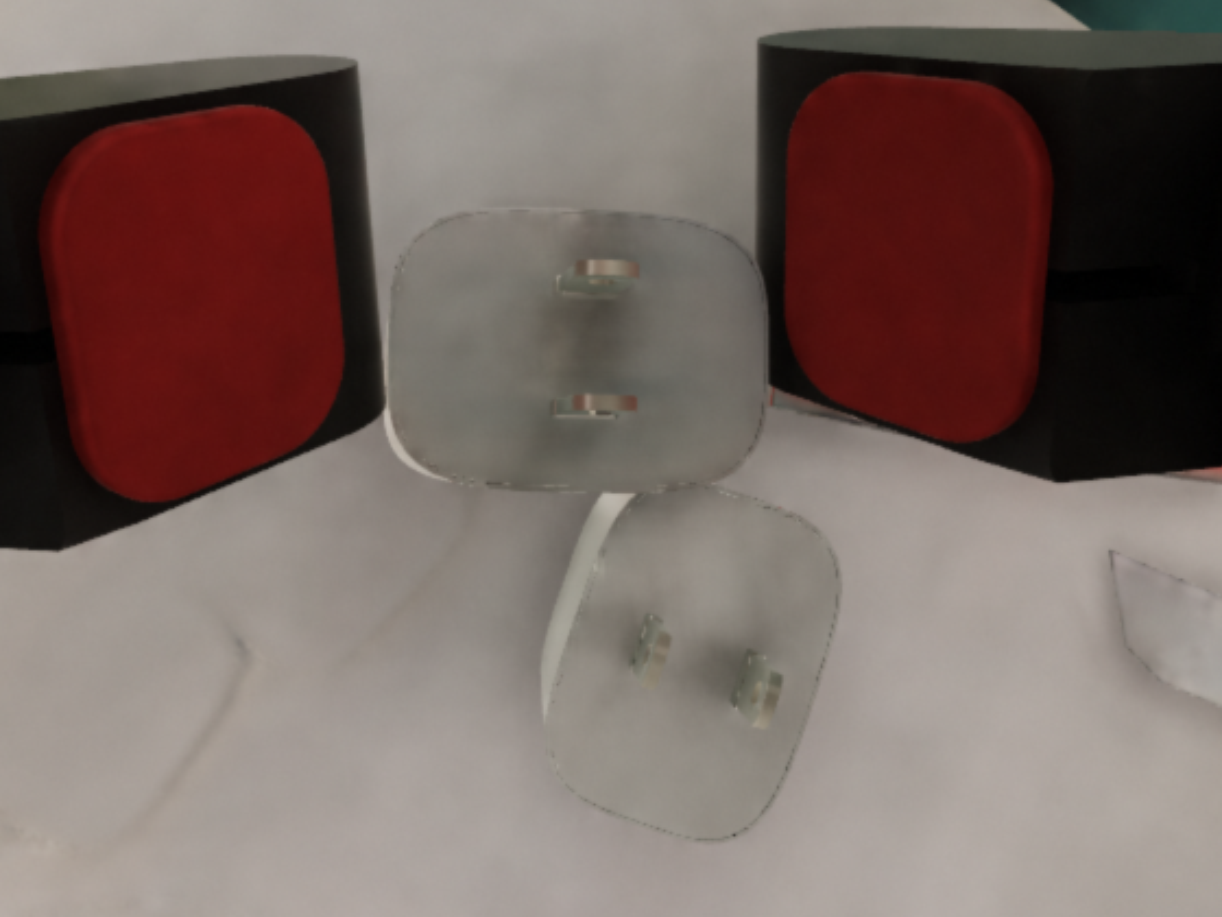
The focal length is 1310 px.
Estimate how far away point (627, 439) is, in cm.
13.9
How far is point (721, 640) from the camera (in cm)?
15.6
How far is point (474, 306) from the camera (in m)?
0.14
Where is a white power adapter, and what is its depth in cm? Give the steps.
Pixel: (607, 374)
Endpoints: (384, 350), (767, 350)
Apparent span = 767 - 384 = 383 px
Real span ≈ 4.1 cm
Depth = focal length * real span / apparent span = 1310 * 4.1 / 383 = 14.0 cm
